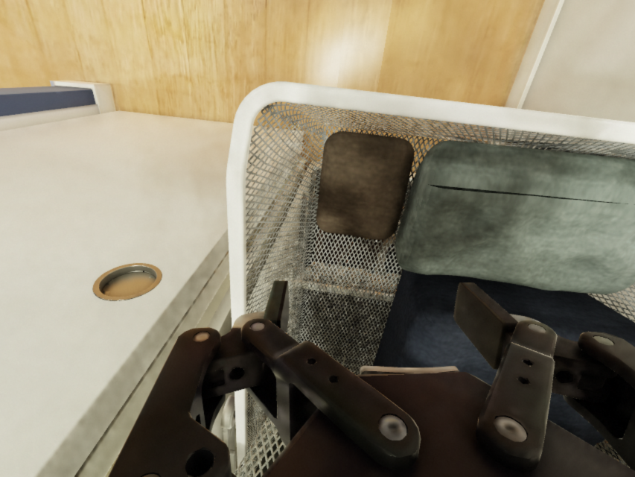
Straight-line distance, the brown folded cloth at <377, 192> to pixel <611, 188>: 18.7cm.
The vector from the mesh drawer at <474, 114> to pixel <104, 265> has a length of 37.1cm.
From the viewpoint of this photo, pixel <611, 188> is 24.9cm away.
